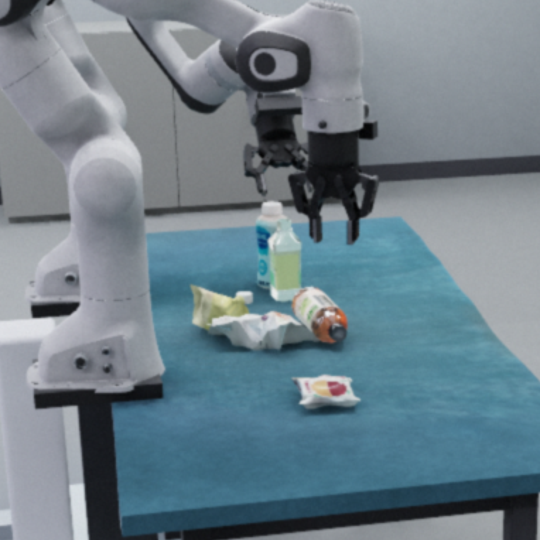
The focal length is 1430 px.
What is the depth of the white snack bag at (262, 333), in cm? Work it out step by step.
True size ~ 6.0 cm
Opposite edges: (261, 315), (264, 349)
Size in the image = sqrt((264 - 261)**2 + (349 - 315)**2) = 34 px
Distance from the camera = focal length * true size / size in the image = 1430 * 6.0 / 34 = 252.4 cm
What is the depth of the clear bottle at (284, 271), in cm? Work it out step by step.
True size ~ 15.9 cm
Opposite edges: (284, 219), (284, 300)
Size in the image = 300 - 219 = 81 px
Distance from the camera = focal length * true size / size in the image = 1430 * 15.9 / 81 = 280.7 cm
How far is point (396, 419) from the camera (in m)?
2.205
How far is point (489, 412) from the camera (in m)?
2.227
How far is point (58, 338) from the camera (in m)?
2.284
